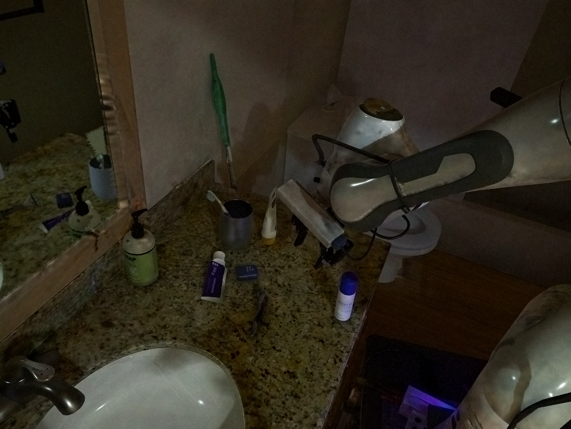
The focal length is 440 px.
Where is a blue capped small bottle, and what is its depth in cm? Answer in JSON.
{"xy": [343, 310], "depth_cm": 95.1}
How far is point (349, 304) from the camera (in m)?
0.939
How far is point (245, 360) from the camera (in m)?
0.872
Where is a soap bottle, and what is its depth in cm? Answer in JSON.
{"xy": [138, 265], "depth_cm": 94.6}
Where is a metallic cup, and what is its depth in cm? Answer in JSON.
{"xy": [240, 234], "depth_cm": 106.6}
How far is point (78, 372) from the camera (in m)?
0.815
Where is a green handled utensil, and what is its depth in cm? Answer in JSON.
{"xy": [221, 100], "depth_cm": 116.8}
